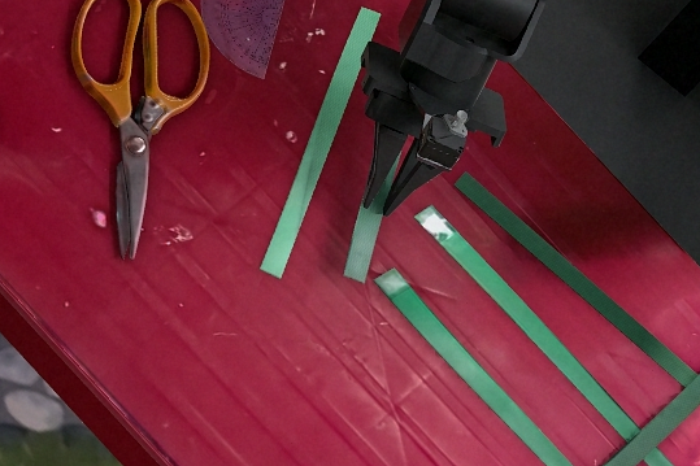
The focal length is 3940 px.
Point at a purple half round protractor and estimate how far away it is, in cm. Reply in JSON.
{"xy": [244, 4], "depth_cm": 277.9}
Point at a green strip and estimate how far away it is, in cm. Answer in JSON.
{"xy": [652, 439], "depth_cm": 275.3}
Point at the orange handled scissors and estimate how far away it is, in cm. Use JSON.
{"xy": [133, 143], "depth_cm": 269.0}
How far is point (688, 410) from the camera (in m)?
2.774
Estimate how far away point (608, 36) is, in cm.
318.4
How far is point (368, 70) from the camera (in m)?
2.657
